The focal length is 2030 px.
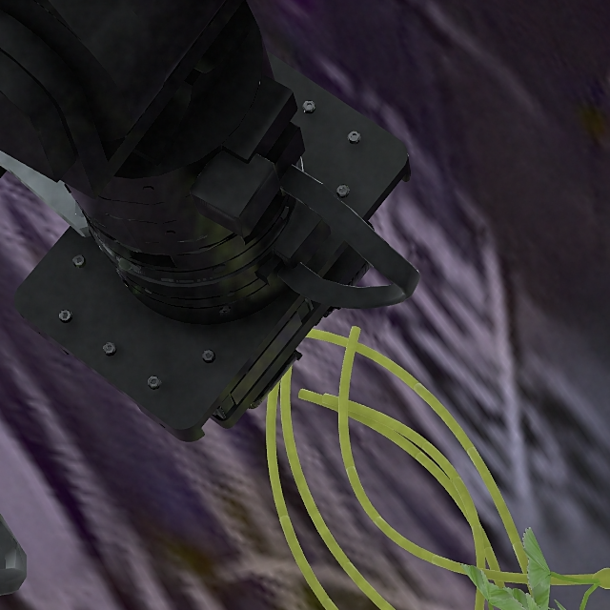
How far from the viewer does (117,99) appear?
0.396 m

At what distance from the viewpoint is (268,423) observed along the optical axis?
0.777 metres

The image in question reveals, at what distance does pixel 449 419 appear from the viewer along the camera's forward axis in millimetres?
743

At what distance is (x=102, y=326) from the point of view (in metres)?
0.554

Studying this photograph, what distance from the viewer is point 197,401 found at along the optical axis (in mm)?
544

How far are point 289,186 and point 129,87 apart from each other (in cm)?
9.4

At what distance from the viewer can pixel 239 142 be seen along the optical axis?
0.452 m

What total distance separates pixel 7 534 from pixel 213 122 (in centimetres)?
10.4

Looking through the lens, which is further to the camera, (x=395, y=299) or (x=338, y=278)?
(x=338, y=278)

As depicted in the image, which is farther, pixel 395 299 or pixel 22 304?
pixel 22 304

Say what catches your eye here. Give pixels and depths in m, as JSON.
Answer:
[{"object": "yellow green runner", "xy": [289, 435], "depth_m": 0.772}]

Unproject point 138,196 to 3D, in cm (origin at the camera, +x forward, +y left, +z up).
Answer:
(46.2, 3.8, 2.5)

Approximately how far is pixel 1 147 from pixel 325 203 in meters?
0.089

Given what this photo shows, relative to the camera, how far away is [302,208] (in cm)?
52.3

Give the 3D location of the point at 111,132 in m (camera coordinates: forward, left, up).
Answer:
(0.413, 0.039, 0.035)

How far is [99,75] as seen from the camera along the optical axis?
1.281ft

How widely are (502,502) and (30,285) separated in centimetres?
22.4
